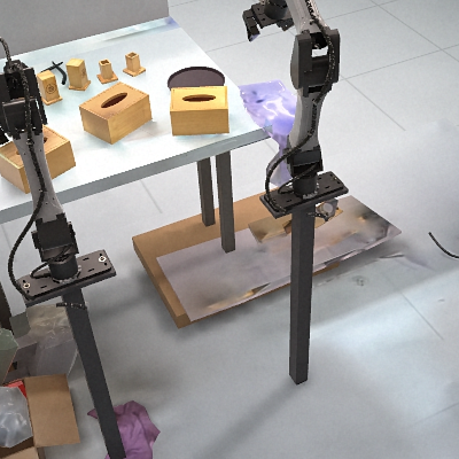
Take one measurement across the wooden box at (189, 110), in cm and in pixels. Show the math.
Real span ≈ 16.0 cm
Edges: (169, 112), (228, 109)
Span in the image = √((228 - 169)² + (112 - 109)²) = 59 px
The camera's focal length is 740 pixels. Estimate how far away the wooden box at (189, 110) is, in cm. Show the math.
Distance from the camera = focal length · real span / span in the image = 740 · 16.0 / 59 = 200.7 cm
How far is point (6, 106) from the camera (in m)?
1.512
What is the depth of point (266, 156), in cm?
327.2
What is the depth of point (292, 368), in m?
2.343
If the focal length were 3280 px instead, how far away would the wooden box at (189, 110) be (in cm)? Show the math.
Distance from the camera = focal length · real span / span in the image = 3280 · 16.0 / 59 = 889.5 cm
